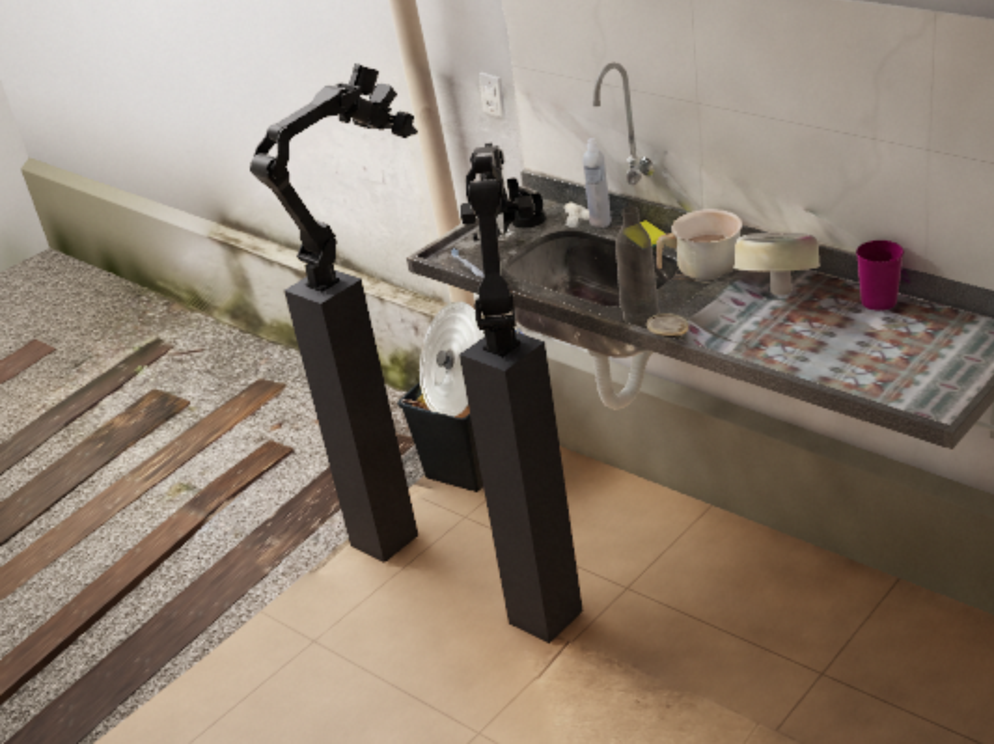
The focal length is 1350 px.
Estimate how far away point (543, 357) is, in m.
3.103
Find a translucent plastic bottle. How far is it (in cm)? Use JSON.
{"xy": [592, 176], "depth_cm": 344.3}
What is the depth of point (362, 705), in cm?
335.5
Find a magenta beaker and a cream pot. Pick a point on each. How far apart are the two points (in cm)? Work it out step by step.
Magenta beaker: at (873, 260), depth ~ 307.1 cm
Cream pot: at (690, 235), depth ~ 332.9 cm
Gap across the image ~ 40.6 cm
Depth gap = 332.9 - 307.1 = 25.8 cm
Distance = sqrt(gap across the image**2 + depth gap**2) = sqrt(40.6**2 + 25.8**2) = 48.1 cm
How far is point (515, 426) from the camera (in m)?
3.091
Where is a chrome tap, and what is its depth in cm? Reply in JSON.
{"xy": [635, 163], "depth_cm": 336.8}
